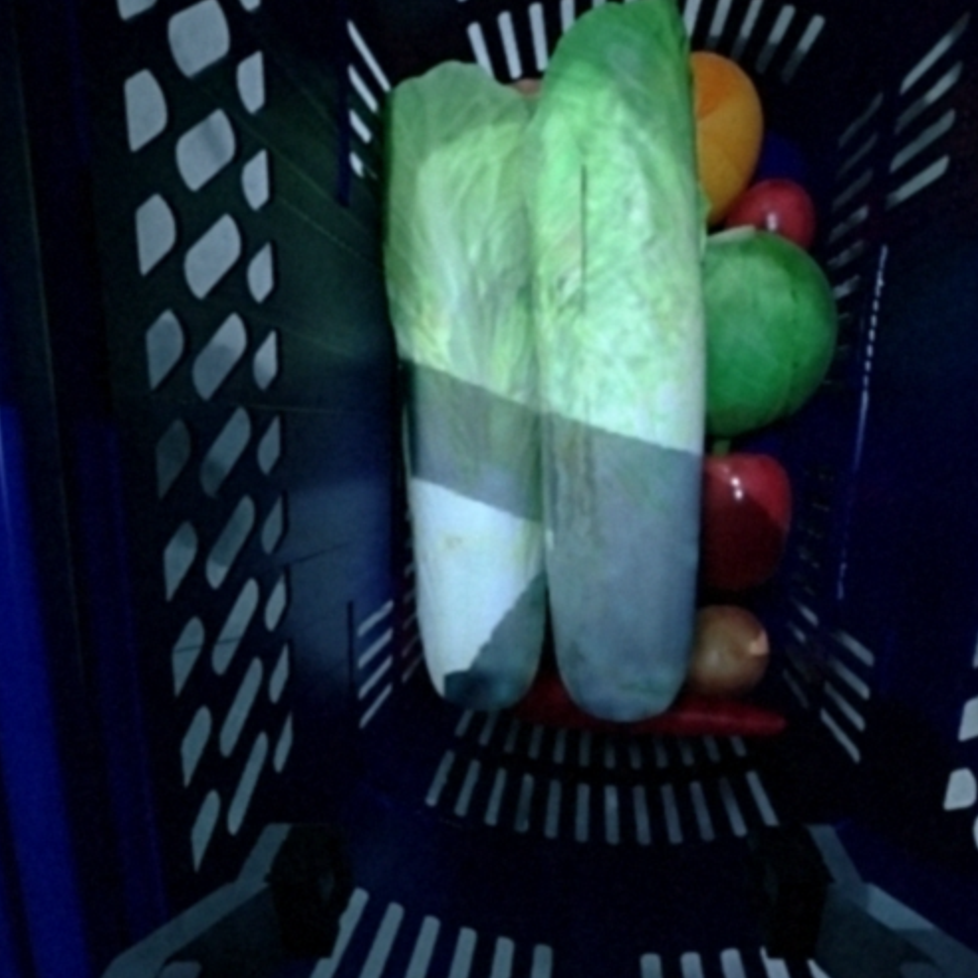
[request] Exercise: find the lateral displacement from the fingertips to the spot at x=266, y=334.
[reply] 91 mm to the left
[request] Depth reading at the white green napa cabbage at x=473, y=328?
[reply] approx. 320 mm
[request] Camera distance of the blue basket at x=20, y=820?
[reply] approx. 165 mm
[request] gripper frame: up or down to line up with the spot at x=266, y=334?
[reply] up
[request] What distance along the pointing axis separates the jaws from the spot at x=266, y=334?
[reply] approx. 135 mm
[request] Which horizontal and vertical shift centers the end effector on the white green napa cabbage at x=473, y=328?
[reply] 32 mm to the left, 90 mm up
